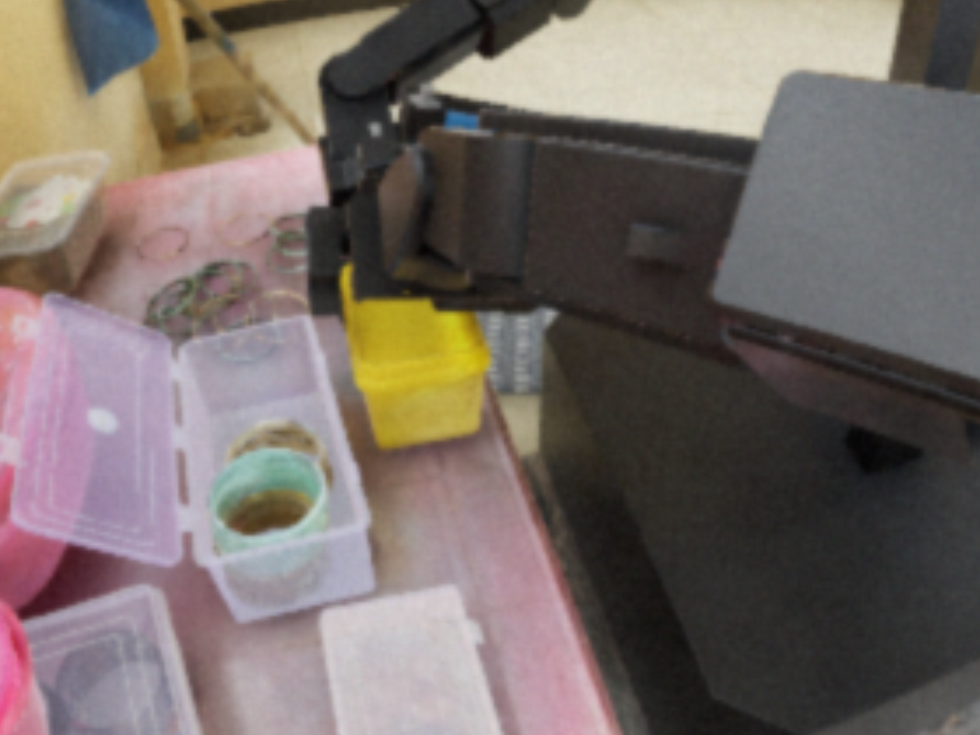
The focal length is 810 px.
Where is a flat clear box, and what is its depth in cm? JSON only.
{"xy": [411, 684], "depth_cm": 39.0}
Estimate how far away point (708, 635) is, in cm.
64.3
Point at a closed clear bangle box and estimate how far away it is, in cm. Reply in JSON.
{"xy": [145, 733], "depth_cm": 35.2}
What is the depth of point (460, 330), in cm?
53.4
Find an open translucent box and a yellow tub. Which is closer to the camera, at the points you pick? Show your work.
Open translucent box: pixel (89, 376), depth ≈ 48.2 cm
Yellow tub: pixel (439, 421), depth ≈ 54.8 cm
Depths: 48.2 < 54.8
Answer: open translucent box
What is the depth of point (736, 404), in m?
0.837
